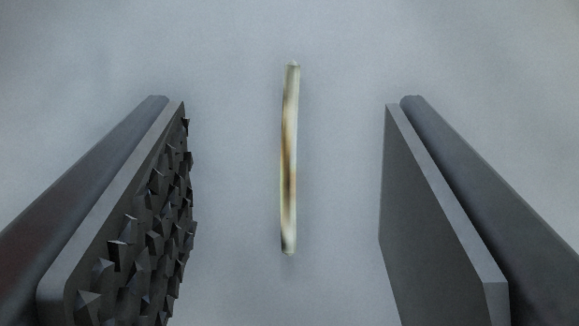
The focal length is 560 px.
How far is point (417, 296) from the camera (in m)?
0.07
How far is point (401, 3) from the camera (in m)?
0.12
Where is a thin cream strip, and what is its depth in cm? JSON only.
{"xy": [294, 69], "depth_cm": 11.7}
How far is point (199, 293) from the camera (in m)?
0.12
